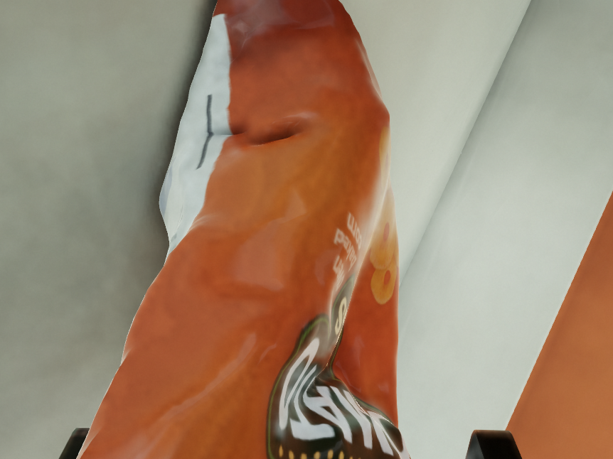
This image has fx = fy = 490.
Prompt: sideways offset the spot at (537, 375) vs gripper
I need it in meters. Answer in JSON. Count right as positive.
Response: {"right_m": 0.158}

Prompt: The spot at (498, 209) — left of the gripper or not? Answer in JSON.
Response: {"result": false}

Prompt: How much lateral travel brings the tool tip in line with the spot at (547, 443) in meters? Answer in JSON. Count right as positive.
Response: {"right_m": 0.160}

